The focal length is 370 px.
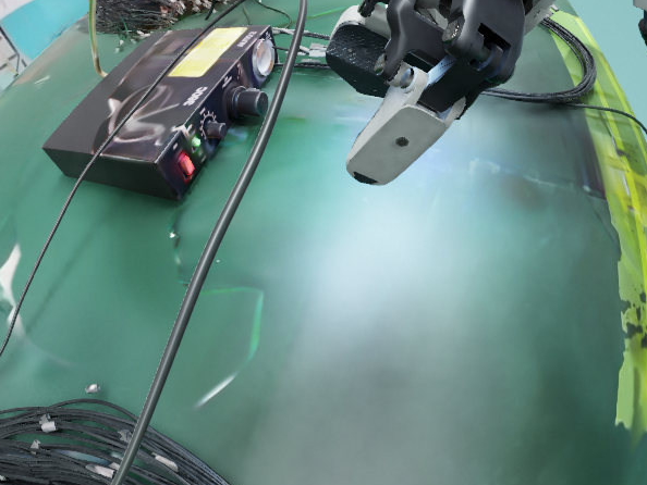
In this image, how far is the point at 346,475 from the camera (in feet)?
0.651

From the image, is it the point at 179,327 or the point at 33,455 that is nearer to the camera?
the point at 179,327

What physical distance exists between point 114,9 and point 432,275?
2.673ft

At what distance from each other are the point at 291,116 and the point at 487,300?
0.262 metres

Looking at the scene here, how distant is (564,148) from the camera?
0.316 m

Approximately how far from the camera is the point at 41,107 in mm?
490

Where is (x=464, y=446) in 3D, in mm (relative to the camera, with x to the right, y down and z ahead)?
(93, 129, 199)

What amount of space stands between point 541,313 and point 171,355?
0.251 metres

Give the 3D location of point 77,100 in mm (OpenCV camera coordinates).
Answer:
(-392, -236, 469)

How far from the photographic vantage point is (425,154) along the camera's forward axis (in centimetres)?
32.7

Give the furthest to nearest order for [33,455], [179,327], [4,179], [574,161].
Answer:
[4,179] > [574,161] > [33,455] > [179,327]

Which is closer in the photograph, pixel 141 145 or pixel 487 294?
pixel 487 294

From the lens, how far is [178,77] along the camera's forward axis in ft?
1.121

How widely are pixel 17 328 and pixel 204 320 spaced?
0.710 ft

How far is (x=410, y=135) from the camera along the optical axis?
0.404 feet

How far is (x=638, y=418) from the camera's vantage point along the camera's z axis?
7.15 inches

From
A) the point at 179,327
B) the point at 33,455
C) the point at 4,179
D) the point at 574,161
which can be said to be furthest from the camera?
the point at 4,179

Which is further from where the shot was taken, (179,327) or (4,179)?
(4,179)

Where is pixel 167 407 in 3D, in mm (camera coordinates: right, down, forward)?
(-111, 120, 229)

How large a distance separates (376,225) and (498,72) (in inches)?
8.06

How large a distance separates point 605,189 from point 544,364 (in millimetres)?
194

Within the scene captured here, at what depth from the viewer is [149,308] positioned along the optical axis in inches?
10.70

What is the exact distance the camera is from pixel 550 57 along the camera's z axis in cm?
40.2
